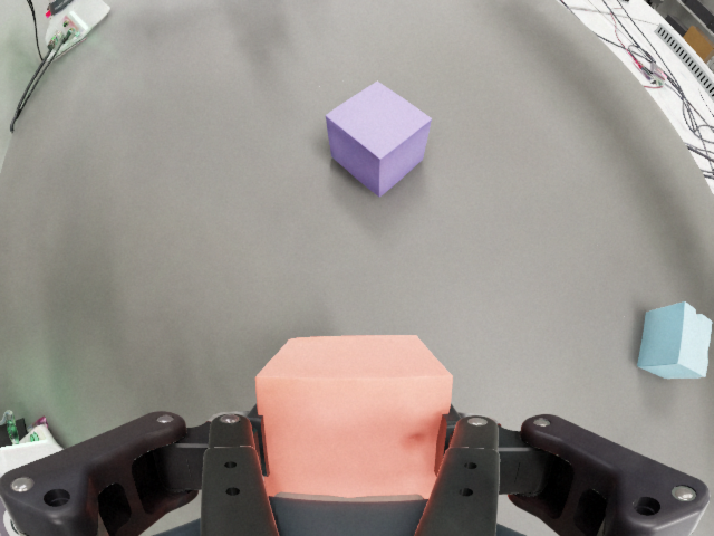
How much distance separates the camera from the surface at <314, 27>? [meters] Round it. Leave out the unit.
0.36

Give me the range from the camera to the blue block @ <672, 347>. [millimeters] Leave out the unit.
184

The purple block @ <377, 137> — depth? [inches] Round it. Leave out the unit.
9

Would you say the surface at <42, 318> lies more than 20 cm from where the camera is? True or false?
True.

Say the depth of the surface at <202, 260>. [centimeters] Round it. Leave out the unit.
27

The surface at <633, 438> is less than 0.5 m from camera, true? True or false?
True.

